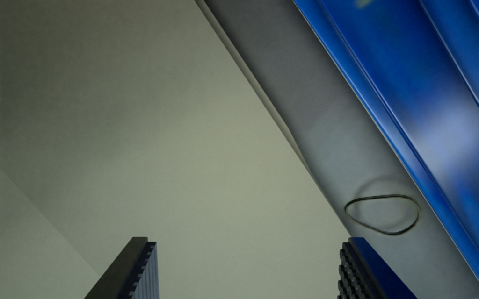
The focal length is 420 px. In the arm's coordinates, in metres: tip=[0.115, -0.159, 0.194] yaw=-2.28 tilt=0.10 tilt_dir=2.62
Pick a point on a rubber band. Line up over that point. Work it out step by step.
Rubber band: pixel (419, 217)
Spot straight below the gripper: (240, 161)
Error right in the image ≈ 0.106 m
Error up in the image ≈ -0.041 m
Image right, in the arm's axes = (cos(yaw), sin(yaw)) = (cos(-2.28), sin(-2.28)) = (-0.651, -0.759)
Image up, in the arm's axes = (-sin(yaw), cos(yaw)) = (0.759, -0.651)
Move = error right * image right + error up * image up = 0.106 * (-0.651, -0.759) + (-0.041) * (0.759, -0.651) = (-0.100, -0.054) m
New position = tip + move = (0.115, -0.159) + (-0.100, -0.054) = (0.015, -0.213) m
Length of the move = sqrt((-0.100)^2 + (-0.054)^2) = 0.114 m
Lined up to begin with (within 0.02 m)? 0.114 >= 0.02, so no
